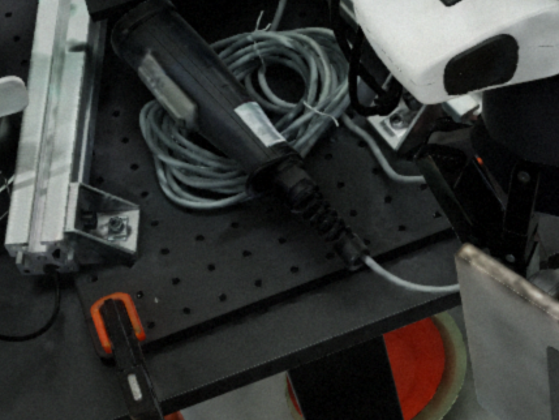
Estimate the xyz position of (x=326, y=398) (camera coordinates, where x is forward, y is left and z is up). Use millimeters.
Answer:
(1247, -37, -147)

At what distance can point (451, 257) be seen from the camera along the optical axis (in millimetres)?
1049

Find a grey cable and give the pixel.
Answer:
(233,56)

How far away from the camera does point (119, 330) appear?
1.016 meters

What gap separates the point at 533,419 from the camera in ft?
2.693

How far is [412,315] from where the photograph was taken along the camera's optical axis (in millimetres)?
1040

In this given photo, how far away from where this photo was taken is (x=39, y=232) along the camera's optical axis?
106.9 cm

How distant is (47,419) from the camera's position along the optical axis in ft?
3.399

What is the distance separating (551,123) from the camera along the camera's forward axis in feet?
2.160

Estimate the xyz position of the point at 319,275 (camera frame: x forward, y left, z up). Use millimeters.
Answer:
(1044, -26, -43)

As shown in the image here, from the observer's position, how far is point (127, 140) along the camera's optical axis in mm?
1137
